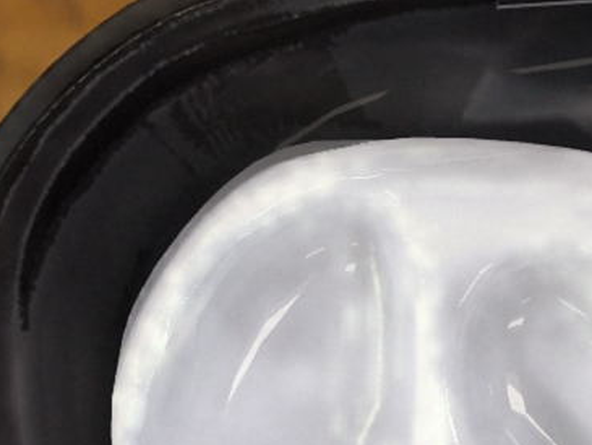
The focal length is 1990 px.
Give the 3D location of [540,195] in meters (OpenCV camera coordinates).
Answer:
(0.020, -0.002, 0.165)

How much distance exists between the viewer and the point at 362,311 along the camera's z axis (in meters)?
0.175

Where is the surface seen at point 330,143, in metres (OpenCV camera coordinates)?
(0.003, -0.008, 0.195)

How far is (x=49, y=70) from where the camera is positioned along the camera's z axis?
0.164 metres

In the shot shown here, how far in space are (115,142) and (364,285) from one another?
0.030 meters

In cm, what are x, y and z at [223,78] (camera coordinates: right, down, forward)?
(-0.7, -1.4, 19.1)

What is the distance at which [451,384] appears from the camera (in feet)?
0.555

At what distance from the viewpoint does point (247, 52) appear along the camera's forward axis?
7.38 inches

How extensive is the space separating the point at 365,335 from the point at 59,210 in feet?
0.107

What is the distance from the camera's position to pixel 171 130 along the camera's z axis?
0.194m

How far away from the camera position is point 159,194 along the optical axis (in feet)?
0.648

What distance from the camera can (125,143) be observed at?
19.1cm

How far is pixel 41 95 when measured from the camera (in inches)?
6.46

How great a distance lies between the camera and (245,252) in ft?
0.563
